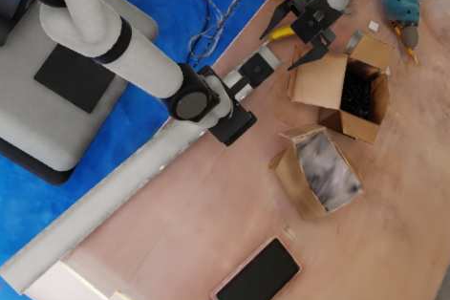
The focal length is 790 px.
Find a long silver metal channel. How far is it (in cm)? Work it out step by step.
Location: (19, 279)
Edges: (91, 188), (113, 212)
Span in pixels = sqrt((113 - 91)**2 + (212 - 188)**2) = 33 px
Actual span ~ 5.1 cm
Depth = focal length * actual span / span in pixels = 790 * 5.1 / 33 = 122.1 cm
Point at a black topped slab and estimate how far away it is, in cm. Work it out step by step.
Location: (257, 271)
Edges: (239, 265), (273, 298)
Span in pixels = sqrt((273 - 239)**2 + (298 - 265)**2) = 47 px
Actual span ~ 8.1 cm
Depth = focal length * actual span / span in pixels = 790 * 8.1 / 47 = 136.1 cm
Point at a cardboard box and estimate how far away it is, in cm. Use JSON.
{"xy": [285, 171], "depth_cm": 141.1}
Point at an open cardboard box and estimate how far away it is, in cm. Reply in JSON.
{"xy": [327, 85], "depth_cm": 146.9}
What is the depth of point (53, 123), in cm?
178.7
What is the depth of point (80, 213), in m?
1.239
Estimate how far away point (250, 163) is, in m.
1.416
